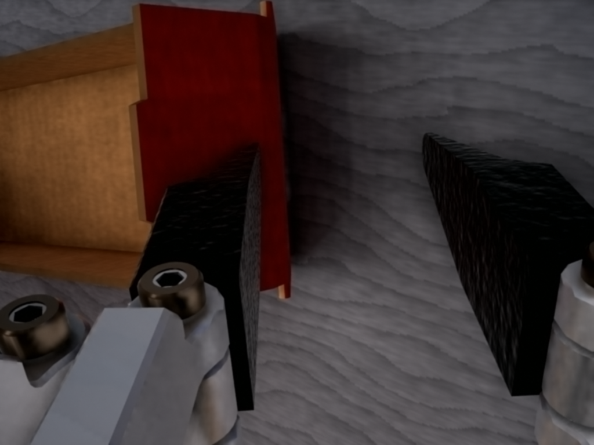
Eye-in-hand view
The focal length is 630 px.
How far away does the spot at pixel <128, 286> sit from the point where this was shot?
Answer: 0.161m.
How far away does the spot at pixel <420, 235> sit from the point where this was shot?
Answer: 0.147m.
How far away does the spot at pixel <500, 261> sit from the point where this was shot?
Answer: 0.081m.
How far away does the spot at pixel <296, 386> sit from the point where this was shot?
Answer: 0.175m.
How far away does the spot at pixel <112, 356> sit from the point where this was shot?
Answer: 0.047m.
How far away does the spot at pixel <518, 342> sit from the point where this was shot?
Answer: 0.076m.
